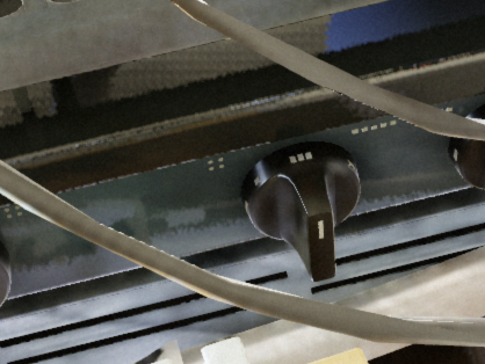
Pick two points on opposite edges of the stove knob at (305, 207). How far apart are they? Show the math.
True size ≈ 5.0 cm
Edges: (277, 238), (353, 158)
Apparent size = √((353 - 277)² + (238 - 158)²) = 110 px
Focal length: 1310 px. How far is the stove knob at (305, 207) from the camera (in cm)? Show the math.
Depth = focal length · true size / apparent size = 1310 · 5.0 / 110 = 59.5 cm
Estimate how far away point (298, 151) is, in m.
0.551
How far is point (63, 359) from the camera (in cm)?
64.0
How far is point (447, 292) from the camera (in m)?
0.610
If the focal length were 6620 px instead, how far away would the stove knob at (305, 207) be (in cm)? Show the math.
Depth = focal length · true size / apparent size = 6620 · 5.0 / 110 = 300.9 cm
